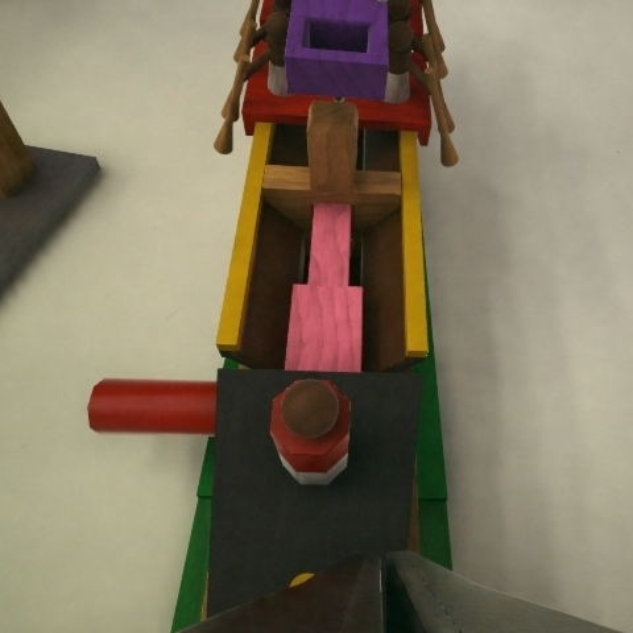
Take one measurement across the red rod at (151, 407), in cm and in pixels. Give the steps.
Physical size ≈ 1.7 cm
Endpoints: (151, 434), (152, 378)
Size in the image = √((152 − 151)² + (434 − 378)²) = 56 px
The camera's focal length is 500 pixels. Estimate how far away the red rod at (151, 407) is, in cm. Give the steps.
Depth = focal length × physical size ÷ size in the image = 500 × 1.7 ÷ 56 = 15.2 cm
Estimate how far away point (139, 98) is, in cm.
33.0
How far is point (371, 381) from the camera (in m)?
0.126
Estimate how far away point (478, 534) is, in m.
0.178
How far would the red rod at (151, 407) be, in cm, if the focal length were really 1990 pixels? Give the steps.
Depth = focal length × physical size ÷ size in the image = 1990 × 1.7 ÷ 56 = 60.4 cm
